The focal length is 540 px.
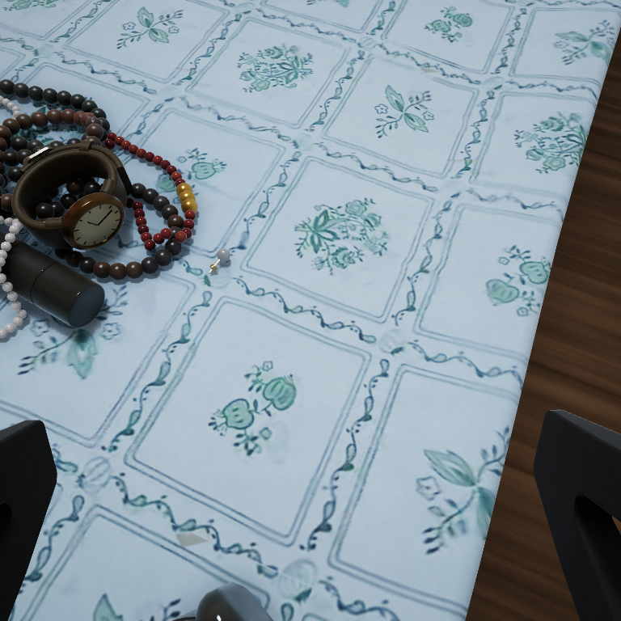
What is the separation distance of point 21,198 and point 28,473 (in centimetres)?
18.9

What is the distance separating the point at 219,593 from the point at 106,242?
16.8cm

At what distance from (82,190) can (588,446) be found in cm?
25.3

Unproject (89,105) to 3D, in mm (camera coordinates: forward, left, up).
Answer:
(298, 123, 114)

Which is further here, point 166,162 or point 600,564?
point 166,162

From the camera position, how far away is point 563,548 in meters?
0.09

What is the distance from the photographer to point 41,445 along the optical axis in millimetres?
96

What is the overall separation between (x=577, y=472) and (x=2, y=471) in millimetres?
89

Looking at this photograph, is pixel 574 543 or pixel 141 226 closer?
pixel 574 543

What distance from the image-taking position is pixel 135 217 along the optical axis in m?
0.27

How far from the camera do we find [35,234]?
241mm

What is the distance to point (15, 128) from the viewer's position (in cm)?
28.4

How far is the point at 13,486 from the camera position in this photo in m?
0.09

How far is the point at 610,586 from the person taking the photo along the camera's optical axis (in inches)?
3.04

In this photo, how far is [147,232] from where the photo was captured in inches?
10.17

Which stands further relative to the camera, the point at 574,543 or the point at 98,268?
the point at 98,268

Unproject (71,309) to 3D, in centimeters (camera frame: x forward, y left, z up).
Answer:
(22.1, 9.8, 0.1)
